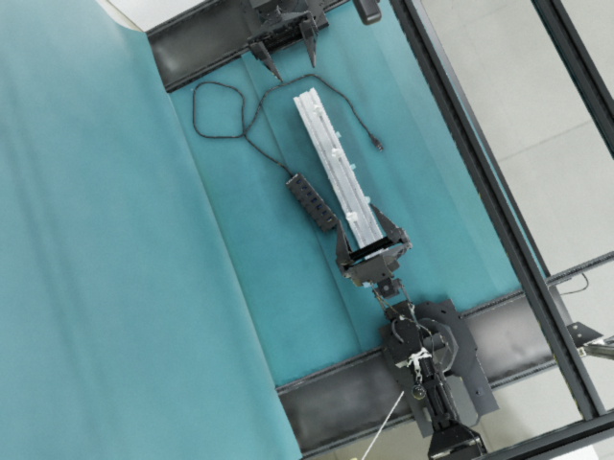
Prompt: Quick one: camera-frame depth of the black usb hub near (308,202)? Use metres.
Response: 1.75 m

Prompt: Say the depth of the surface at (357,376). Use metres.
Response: 1.69 m

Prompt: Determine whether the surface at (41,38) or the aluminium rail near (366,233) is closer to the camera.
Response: the surface at (41,38)

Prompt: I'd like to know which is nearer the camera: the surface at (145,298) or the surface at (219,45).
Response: the surface at (145,298)

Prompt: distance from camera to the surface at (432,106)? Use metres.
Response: 1.73 m

